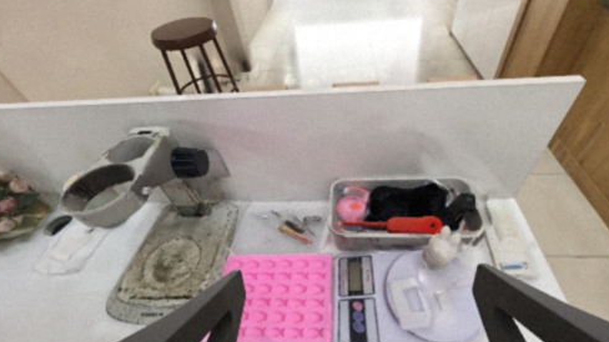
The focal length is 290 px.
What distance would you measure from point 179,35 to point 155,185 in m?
1.181

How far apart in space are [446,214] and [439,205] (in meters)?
0.018

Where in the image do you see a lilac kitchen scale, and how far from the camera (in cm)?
[357, 278], 44.7 cm

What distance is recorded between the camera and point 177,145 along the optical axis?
0.497 meters

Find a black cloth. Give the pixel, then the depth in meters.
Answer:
[407, 199], 0.491 meters

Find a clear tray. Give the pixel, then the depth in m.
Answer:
[238, 231], 0.565 m

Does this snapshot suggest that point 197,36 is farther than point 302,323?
Yes

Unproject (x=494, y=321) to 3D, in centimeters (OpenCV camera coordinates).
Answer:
(6.3, 5.0, 8.7)

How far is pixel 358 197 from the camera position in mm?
537

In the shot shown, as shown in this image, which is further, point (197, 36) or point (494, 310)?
point (197, 36)

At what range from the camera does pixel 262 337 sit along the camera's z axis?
41.6 centimetres

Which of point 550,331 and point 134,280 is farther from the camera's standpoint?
point 134,280

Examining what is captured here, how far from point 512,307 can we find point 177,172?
0.478 metres

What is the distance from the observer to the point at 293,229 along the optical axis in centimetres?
53.9

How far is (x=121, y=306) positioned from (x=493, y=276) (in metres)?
0.560

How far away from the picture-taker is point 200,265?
50.3cm

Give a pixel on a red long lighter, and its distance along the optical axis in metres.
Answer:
(418, 226), 0.451 metres

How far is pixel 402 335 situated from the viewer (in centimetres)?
37.6

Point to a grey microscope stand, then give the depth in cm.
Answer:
(147, 278), 50.2 cm

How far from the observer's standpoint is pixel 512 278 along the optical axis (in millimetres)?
82

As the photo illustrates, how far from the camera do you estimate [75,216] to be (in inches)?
14.29

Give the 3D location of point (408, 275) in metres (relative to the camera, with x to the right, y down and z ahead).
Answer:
(0.163, 0.163, 0.425)
